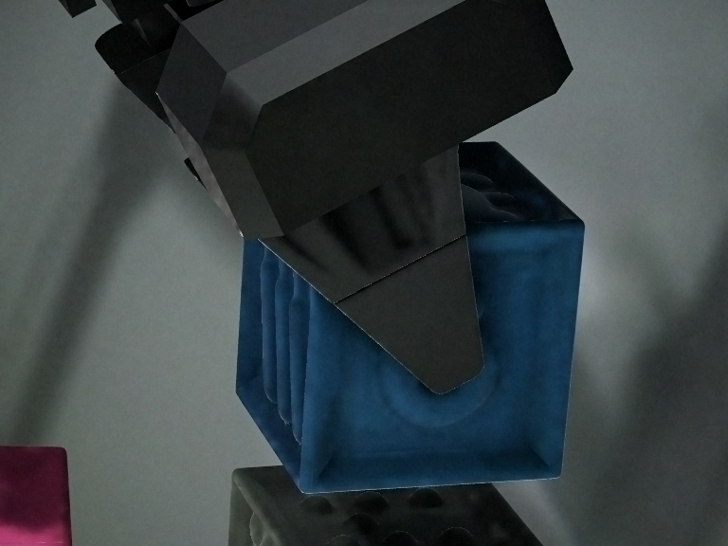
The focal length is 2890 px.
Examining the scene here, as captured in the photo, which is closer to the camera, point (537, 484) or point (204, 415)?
point (537, 484)

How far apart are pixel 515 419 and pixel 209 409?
1236 mm

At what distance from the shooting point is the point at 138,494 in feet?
6.110

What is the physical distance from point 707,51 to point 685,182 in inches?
2.80

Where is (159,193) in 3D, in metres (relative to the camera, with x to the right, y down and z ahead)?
(-0.127, -0.049, 1.791)

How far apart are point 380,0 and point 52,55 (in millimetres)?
1393

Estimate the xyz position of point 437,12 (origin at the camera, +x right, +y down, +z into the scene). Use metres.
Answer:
(0.012, -0.042, 0.463)

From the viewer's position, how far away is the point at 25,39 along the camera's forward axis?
1.857 metres

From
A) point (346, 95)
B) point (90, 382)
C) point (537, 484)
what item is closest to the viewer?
point (346, 95)

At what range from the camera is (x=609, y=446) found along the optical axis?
1.566 m

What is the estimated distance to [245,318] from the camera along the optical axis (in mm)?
597

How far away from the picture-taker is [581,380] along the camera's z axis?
157.1cm

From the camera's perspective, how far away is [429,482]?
1.850 feet

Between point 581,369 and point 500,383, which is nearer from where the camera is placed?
point 500,383

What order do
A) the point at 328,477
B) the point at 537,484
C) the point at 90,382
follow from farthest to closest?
the point at 90,382 > the point at 537,484 > the point at 328,477

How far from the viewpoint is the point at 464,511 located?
1.994 feet

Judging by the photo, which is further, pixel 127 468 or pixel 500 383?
pixel 127 468

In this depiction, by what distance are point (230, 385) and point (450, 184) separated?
1.255m

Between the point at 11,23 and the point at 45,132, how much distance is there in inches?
2.92

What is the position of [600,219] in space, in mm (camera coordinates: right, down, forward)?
(126, -29, 1540)

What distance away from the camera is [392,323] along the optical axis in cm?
54.4

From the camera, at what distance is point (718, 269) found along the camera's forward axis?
1.489m

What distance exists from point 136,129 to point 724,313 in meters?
0.460
